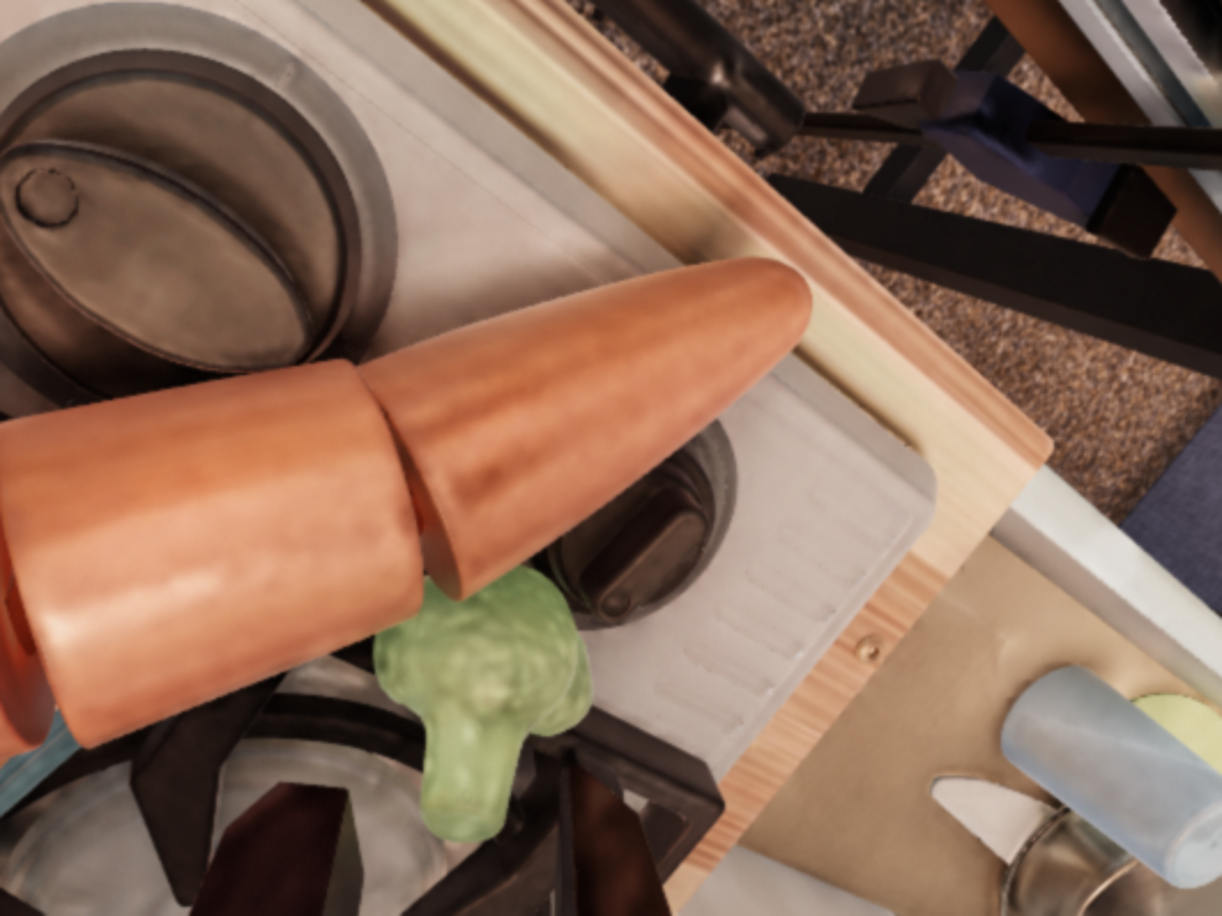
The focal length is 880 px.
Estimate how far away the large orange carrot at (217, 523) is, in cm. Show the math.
Actual size: about 3.4 cm
Opposite edges: (191, 384), (249, 685)
Size in pixels = sqrt((249 - 191)^2 + (685 - 384)^2) = 307 px
Distance from the camera = focal length * actual size / size in pixels = 880 * 3.4 / 307 = 9.7 cm
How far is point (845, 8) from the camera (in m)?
0.695
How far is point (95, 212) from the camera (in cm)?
9.6
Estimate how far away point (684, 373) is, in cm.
11.6
